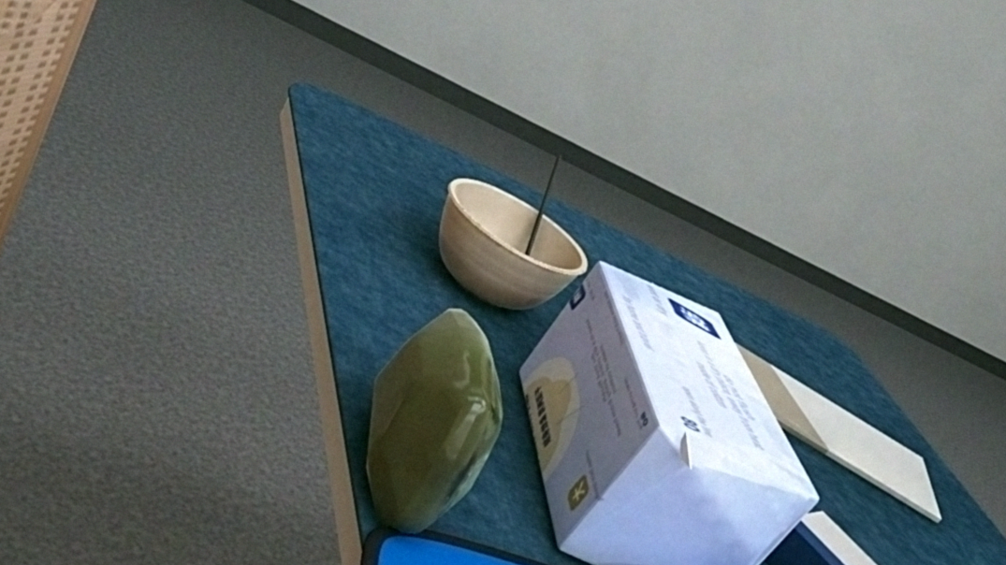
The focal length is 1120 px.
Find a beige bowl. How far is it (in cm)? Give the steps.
Location: (477, 252)
Edges: (442, 213), (562, 288)
Apparent size = √((562 - 442)² + (288 - 213)²) = 142 px
Physical size ≈ 10.7 cm
Distance = focal length · physical size / apparent size = 1120 · 10.7 / 142 = 84.4 cm
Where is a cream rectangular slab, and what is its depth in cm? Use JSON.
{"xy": [785, 405], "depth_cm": 102.2}
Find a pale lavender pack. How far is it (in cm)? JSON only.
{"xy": [601, 397], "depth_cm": 65.6}
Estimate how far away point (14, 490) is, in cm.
151.4
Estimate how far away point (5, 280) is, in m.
1.886
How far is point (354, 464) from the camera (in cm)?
60.0
